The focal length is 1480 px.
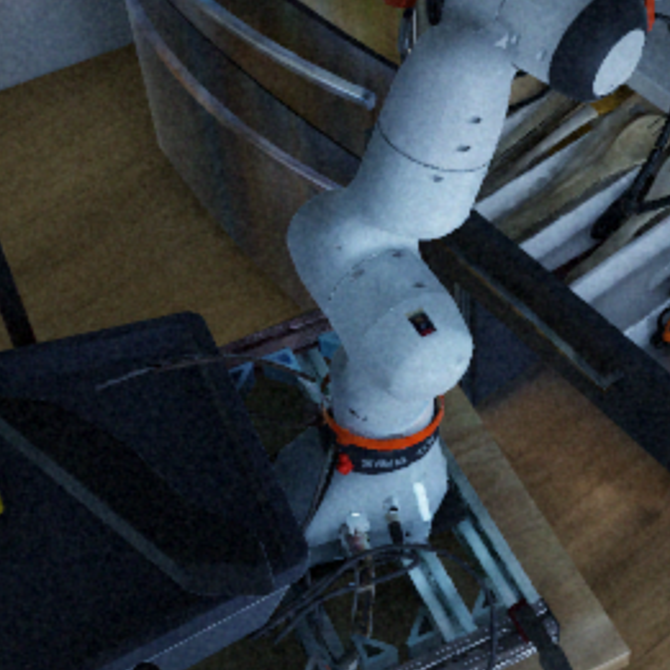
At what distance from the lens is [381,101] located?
214.1 cm

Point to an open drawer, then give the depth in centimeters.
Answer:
(630, 383), 176.8 centimeters

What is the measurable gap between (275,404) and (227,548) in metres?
0.47

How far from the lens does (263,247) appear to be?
111.67 inches

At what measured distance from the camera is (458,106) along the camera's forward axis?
49.84 inches

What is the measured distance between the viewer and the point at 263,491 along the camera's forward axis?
1524 mm

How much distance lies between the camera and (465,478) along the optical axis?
1.73 meters

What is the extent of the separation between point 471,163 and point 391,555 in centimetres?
50.4

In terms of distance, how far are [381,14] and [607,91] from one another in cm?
76.6

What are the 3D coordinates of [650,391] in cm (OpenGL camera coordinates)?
(37.1, -6.6, -173.7)

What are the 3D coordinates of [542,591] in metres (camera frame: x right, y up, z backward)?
(0.234, -0.287, -1.674)

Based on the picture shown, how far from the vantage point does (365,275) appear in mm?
1415

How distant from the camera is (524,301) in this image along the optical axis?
1878mm

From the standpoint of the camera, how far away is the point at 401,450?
5.198ft
